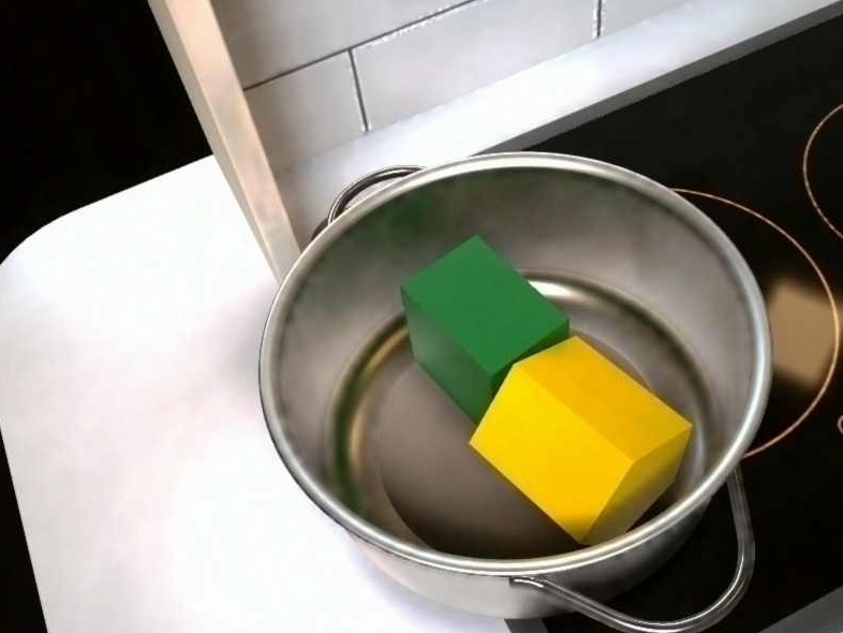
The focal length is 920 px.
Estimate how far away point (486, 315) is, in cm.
23.7
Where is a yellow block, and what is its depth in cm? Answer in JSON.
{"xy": [623, 461], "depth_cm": 20.9}
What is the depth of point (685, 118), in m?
0.327
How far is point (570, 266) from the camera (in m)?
0.280
